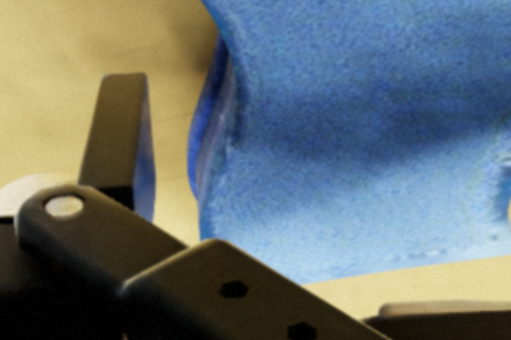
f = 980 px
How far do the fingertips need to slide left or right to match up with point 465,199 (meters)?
Right 0.020 meters.

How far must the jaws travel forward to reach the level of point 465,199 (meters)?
0.014 meters.

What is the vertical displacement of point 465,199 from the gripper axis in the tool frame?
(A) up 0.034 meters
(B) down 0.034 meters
(B)

